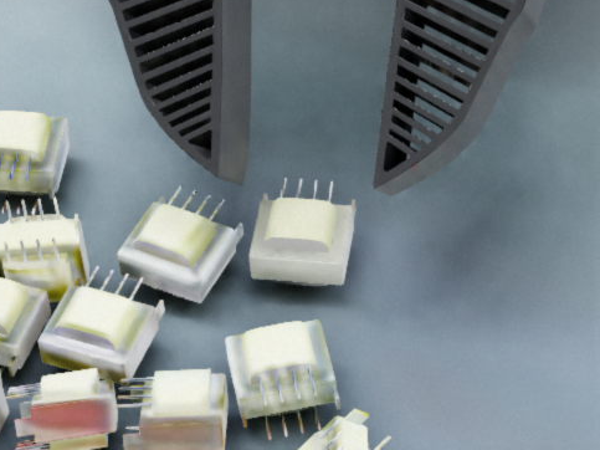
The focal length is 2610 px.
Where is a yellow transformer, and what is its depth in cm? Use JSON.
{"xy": [297, 247], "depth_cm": 48.4}
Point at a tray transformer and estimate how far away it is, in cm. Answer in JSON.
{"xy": [185, 402], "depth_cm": 45.6}
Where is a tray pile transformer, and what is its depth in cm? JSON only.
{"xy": [50, 413], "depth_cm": 45.8}
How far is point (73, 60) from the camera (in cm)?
53.9
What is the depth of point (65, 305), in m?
0.481
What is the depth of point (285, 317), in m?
0.488
